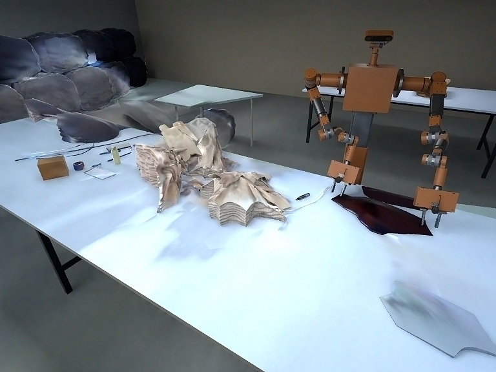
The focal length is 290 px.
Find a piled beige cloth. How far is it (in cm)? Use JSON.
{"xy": [245, 186], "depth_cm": 145.7}
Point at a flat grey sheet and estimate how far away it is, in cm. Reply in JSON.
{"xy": [452, 330], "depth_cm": 89.5}
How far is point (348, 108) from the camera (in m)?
1.833
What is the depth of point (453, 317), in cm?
94.0
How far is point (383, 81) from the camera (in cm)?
170.3
